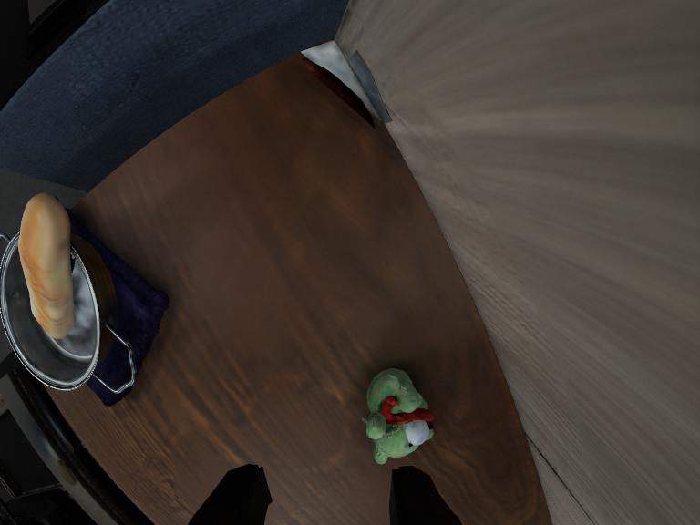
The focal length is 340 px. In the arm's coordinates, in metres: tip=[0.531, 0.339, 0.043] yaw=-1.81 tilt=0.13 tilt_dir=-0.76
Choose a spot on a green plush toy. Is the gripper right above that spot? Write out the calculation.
Green plush toy: at (396, 430)
Spot straight below the gripper: (326, 380)
Offset right in the image ≈ 0.042 m
Offset up in the image ≈ -0.023 m
Image right, in the arm's axes = (cos(yaw), sin(yaw)) = (cos(-1.81), sin(-1.81)) = (-0.237, -0.972)
Image up, in the arm's axes = (-sin(yaw), cos(yaw)) = (0.972, -0.237)
Move = offset right × image right + offset up × image up = 0.042 × (-0.237, -0.972) + (-0.023) × (0.972, -0.237) = (-0.032, -0.035) m
Goal = tip + move = (0.531, 0.339) + (-0.032, -0.035) = (0.499, 0.304) m
Distance to move = √((-0.032)² + (-0.035)²) = 0.047 m
Lined up (within 0.02 m)? 0.047 ≥ 0.02, so no
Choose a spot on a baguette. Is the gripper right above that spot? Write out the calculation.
Baguette: at (45, 291)
Spot straight below the gripper: (326, 380)
Offset right in the image ≈ -0.146 m
Offset up in the image ≈ 0.070 m
Image right, in the arm's axes = (cos(yaw), sin(yaw)) = (cos(-1.81), sin(-1.81)) = (-0.237, -0.972)
Image up, in the arm's axes = (-sin(yaw), cos(yaw)) = (0.972, -0.237)
Move = offset right × image right + offset up × image up = -0.146 × (-0.237, -0.972) + 0.070 × (0.972, -0.237) = (0.103, 0.125) m
Goal = tip + move = (0.531, 0.339) + (0.103, 0.125) = (0.634, 0.464) m
Distance to move = √(0.103² + 0.125²) = 0.162 m
Lined up (within 0.02 m)? 0.162 ≥ 0.02, so no
